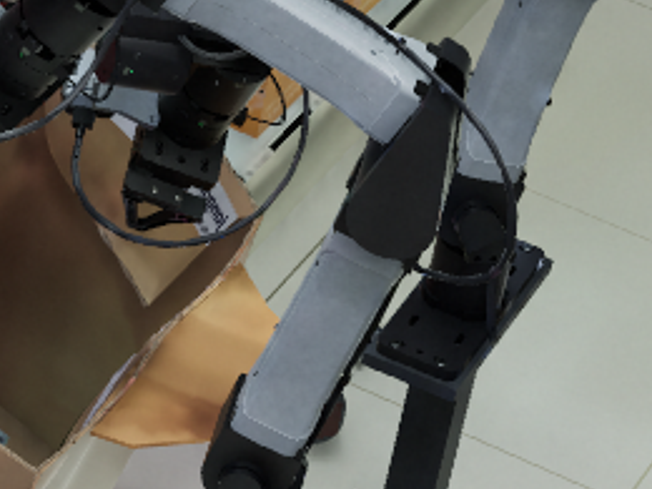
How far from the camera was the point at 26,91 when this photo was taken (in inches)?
117.51

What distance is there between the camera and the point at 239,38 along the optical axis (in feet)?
9.590

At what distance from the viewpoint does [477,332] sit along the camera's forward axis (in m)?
3.480

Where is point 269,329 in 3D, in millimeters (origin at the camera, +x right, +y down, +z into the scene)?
(-44, 66, 3416)

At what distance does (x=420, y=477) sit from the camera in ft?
11.807

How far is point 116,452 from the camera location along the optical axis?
3613 millimetres

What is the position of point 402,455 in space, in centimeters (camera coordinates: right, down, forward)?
(6.2, 17.2, 359.5)

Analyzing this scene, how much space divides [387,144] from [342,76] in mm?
56

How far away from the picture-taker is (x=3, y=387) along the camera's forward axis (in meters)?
3.753

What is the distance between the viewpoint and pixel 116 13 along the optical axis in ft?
9.538

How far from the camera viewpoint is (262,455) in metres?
3.103

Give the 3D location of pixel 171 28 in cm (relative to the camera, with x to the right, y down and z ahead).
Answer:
(-11.5, -16.1, 327.1)

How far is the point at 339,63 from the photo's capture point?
2.920 meters
